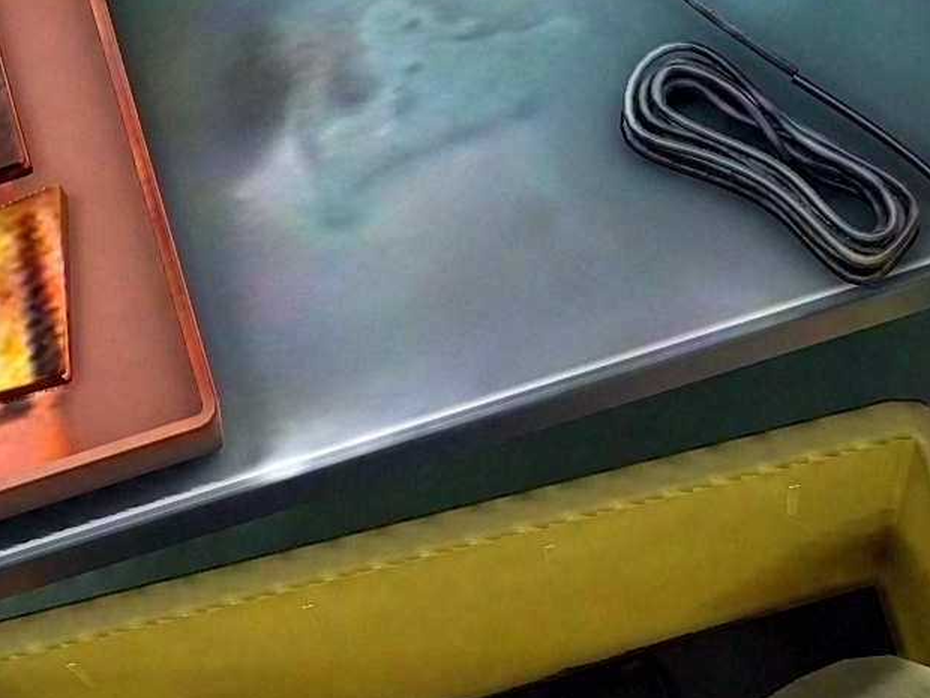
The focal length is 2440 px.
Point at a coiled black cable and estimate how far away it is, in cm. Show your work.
Position in the image: (806, 210)
Edges: (631, 72), (904, 254)
Apparent size = sqrt((904 - 631)^2 + (254 - 72)^2) = 328 px
True size ≈ 11.1 cm
Distance = focal length * true size / apparent size = 2440 * 11.1 / 328 = 82.6 cm
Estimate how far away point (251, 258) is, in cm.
86.5
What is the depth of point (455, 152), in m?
0.87
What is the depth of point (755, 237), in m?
0.83
